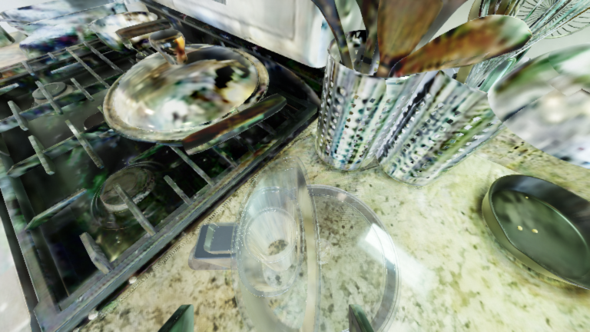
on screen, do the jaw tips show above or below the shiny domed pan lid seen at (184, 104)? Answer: below
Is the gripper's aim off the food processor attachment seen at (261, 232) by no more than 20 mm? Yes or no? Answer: no
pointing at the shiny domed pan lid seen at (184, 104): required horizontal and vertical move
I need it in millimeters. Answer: 143 left and 185 up
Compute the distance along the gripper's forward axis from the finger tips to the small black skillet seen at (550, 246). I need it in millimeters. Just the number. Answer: 148
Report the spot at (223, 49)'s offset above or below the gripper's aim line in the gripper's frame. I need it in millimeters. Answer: 321 up
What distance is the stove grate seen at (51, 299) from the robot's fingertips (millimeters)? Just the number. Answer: 293
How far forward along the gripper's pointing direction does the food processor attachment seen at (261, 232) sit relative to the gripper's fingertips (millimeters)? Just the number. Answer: 57
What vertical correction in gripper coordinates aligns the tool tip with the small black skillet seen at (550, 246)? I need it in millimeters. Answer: 16 down
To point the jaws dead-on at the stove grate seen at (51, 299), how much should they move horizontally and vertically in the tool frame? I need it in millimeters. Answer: 269 left and 59 down
